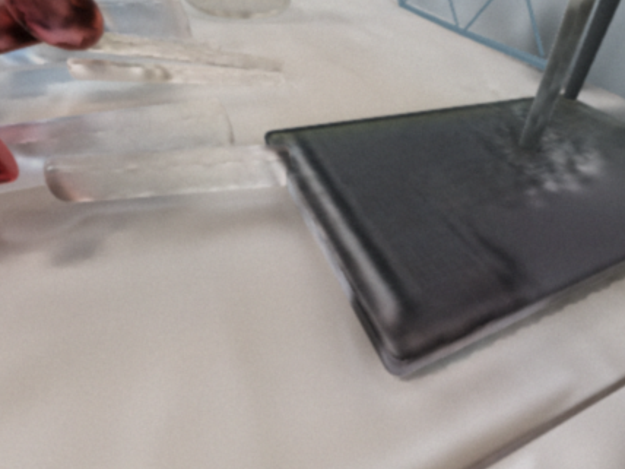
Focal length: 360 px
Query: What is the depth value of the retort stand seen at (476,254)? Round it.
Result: About 7 centimeters.
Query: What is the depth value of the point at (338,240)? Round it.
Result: About 8 centimeters.
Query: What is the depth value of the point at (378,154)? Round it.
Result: About 11 centimeters.
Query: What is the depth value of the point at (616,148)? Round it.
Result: About 11 centimeters.
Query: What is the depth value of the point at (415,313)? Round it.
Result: About 6 centimeters.
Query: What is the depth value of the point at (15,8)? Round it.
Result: About 10 centimeters.
